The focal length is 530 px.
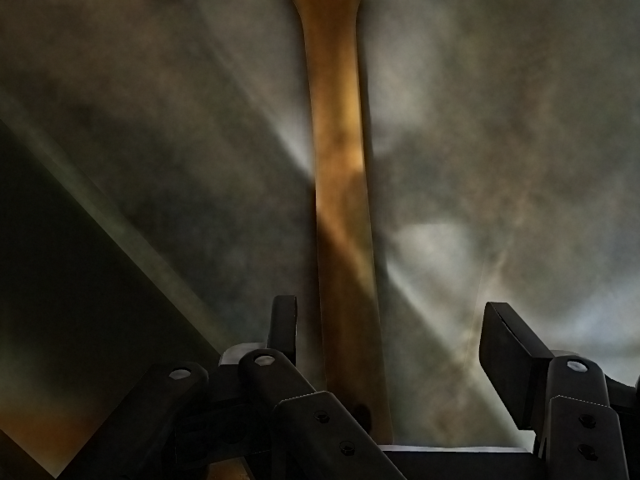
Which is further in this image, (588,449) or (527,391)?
(527,391)

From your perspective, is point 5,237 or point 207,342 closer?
point 5,237

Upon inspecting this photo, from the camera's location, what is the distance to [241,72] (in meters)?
0.233

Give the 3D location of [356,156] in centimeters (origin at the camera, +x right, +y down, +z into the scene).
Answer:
(1.6, -3.7, 23.3)

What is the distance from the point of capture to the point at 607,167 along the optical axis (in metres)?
0.259

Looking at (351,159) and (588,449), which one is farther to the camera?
(351,159)

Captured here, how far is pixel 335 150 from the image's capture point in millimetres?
231

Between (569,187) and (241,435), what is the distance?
0.211m

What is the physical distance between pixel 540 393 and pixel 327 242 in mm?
123

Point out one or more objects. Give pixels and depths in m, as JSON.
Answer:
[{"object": "wooden spatula", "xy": [337, 66], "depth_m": 0.226}]

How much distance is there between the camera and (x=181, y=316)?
0.239m

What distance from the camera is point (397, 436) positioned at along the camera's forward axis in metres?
0.275

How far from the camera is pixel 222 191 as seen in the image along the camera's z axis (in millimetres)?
242

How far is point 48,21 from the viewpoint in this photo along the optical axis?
221mm

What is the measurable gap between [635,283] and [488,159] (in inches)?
4.05

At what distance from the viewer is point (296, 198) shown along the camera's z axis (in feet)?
0.808

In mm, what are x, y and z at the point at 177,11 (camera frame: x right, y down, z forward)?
(-61, -98, 226)

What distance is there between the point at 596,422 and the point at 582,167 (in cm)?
19.2
